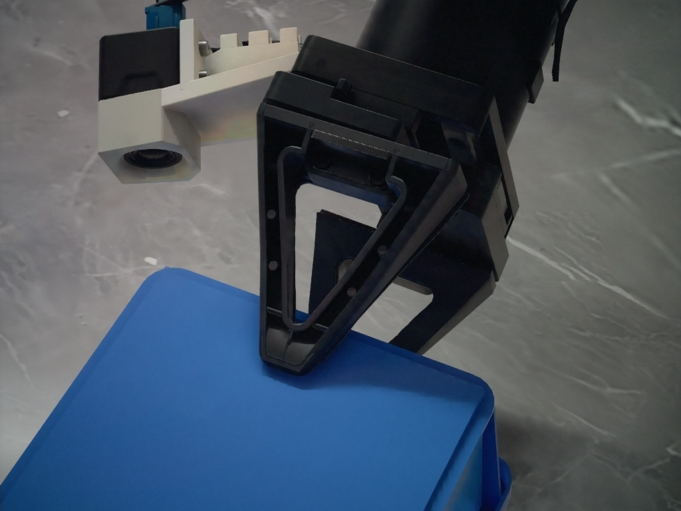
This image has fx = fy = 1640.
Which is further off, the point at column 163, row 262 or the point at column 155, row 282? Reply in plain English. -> It would be the point at column 163, row 262.
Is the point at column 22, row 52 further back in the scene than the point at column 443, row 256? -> yep
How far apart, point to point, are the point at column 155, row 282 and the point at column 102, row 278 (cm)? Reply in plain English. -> That's roughly 14.9 cm.
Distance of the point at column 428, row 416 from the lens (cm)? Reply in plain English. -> I'd estimate 48.7 cm.
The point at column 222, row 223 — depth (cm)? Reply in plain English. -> I'd estimate 68.8 cm.
